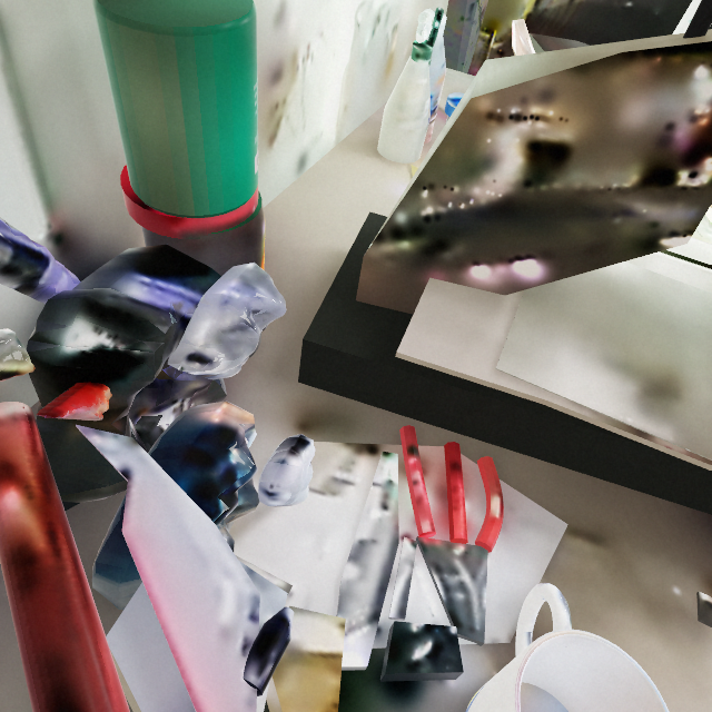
range to the off-white plate at [461, 340]: 0.431 metres
range to the red-handled pliers at [450, 561]: 0.410 metres
front-most of the long flat strip at [376, 547], the green spray can at [211, 52]: the green spray can
point [177, 236] vs point [193, 659] depth delta: 0.136 metres
